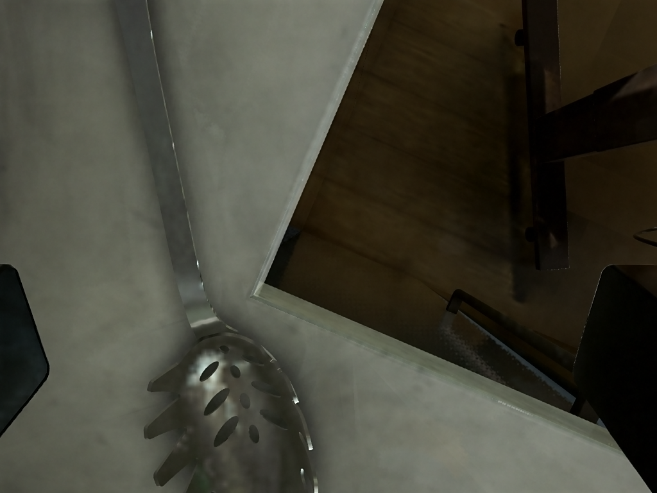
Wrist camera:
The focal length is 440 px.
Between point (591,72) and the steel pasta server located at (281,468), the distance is 1.224 m.
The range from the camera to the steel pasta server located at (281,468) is 0.197 m.
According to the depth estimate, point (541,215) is 1.048 m from the camera.
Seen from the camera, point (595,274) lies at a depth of 1.124 m.
